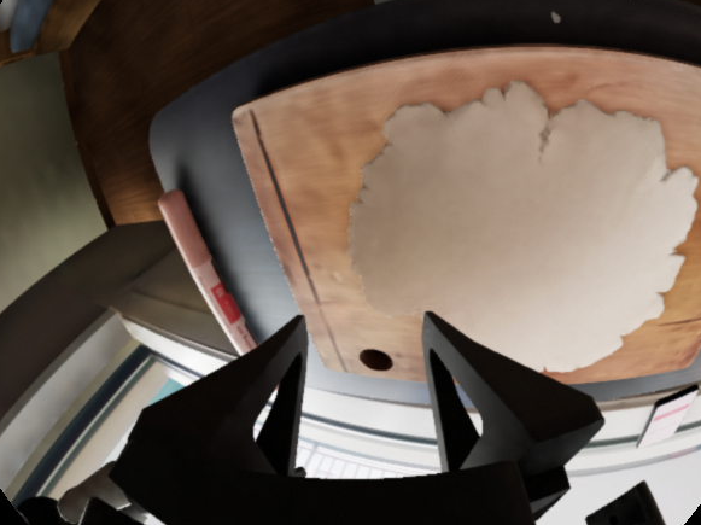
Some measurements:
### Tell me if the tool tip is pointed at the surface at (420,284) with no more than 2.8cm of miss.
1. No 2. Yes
1

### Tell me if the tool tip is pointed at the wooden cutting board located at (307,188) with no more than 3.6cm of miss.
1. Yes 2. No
2

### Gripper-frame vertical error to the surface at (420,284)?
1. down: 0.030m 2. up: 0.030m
1

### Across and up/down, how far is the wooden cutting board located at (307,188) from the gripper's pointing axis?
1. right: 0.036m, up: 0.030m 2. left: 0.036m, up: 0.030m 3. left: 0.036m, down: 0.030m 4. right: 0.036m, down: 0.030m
2

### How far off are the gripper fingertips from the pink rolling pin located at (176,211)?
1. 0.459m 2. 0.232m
2

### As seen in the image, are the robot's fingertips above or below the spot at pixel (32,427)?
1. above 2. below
1

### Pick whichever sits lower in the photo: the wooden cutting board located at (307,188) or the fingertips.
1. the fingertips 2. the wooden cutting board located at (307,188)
1

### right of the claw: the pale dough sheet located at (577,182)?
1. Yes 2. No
1

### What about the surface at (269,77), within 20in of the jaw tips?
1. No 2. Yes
2

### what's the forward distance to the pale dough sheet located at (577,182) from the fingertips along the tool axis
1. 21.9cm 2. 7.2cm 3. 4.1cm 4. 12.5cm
3

